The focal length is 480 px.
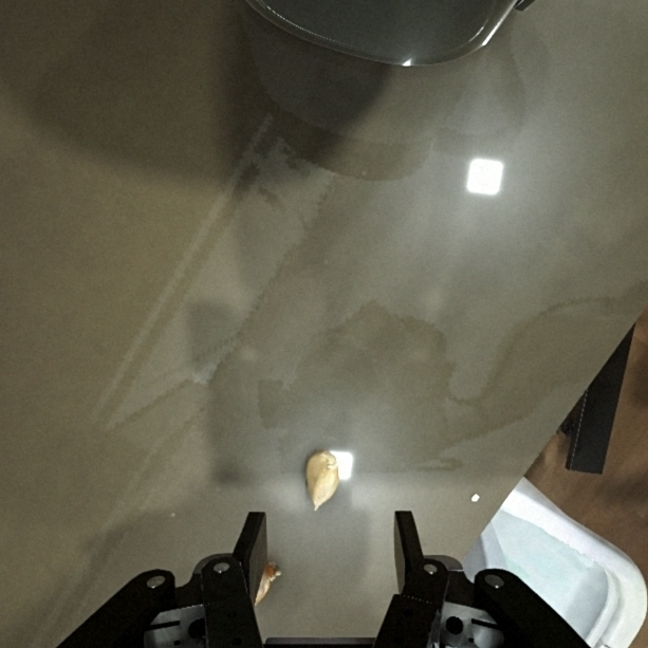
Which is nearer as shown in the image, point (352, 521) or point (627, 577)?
point (352, 521)

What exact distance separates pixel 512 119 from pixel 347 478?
203 millimetres

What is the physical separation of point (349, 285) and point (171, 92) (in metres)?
0.128

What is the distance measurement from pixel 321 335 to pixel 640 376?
119.7 cm

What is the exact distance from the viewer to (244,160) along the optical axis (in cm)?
24.7

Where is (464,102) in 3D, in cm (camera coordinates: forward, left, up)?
(24.0, -7.0, 10.9)

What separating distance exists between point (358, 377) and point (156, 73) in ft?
0.594

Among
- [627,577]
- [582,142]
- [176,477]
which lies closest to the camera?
[582,142]

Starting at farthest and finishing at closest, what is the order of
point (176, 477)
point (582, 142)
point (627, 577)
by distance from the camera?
point (627, 577) > point (176, 477) > point (582, 142)

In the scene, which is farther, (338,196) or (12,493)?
(12,493)

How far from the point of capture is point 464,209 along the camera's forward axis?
0.245 meters

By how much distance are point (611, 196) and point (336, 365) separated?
0.538ft

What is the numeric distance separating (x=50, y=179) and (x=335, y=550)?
24.6 centimetres

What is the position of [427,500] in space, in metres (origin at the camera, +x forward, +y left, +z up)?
(0.259, -0.057, -0.097)

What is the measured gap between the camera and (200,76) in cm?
24.4

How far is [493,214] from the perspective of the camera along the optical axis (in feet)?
0.802

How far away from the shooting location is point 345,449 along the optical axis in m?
0.258

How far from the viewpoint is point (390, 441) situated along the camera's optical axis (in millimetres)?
257

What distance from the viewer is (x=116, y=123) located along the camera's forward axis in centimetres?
24.8

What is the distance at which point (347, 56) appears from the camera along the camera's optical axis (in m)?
0.241

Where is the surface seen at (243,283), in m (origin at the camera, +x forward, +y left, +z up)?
(0.252, 0.041, 0.020)

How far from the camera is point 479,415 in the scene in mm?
254
